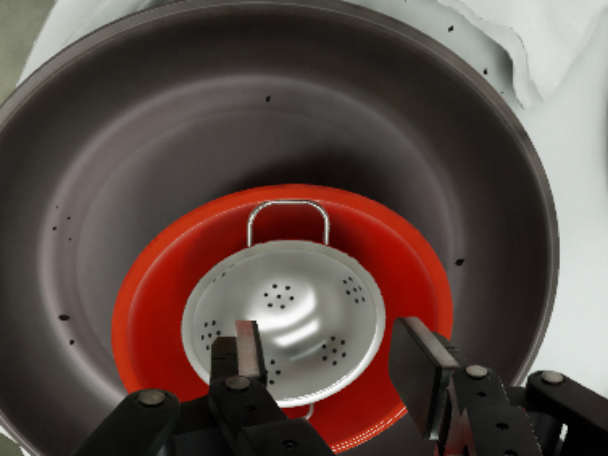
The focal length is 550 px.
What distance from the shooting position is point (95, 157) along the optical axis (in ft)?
0.855

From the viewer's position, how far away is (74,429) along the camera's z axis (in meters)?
0.303

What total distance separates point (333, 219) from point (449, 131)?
0.074m

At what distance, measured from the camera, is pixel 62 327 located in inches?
11.75

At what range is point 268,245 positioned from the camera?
0.801 ft

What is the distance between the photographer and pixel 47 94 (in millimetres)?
209

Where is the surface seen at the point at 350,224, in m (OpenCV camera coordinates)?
(0.024, -0.002, 0.278)

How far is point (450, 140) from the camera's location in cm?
27.3

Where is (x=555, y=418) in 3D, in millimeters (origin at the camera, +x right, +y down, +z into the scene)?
(58, 43, 114)

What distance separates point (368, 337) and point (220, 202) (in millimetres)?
111

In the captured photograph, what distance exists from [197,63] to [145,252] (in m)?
0.091

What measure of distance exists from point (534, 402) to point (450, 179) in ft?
0.600

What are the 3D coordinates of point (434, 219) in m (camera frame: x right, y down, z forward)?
(0.072, -0.004, 0.301)

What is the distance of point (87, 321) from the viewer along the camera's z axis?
0.299 meters

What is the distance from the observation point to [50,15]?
235 mm

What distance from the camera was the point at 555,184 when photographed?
12.08 inches
